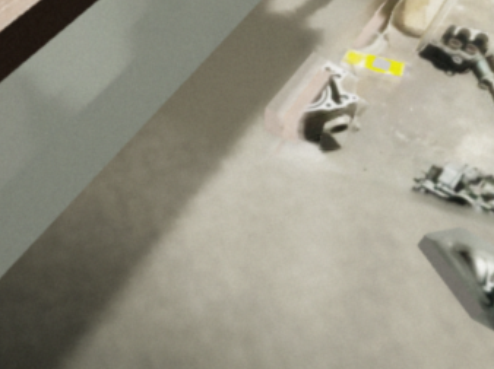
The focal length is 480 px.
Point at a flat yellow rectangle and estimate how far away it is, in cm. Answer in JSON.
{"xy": [358, 66], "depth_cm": 101.6}
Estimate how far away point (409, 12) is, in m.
1.055
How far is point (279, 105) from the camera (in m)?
0.898
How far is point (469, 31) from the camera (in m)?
1.036
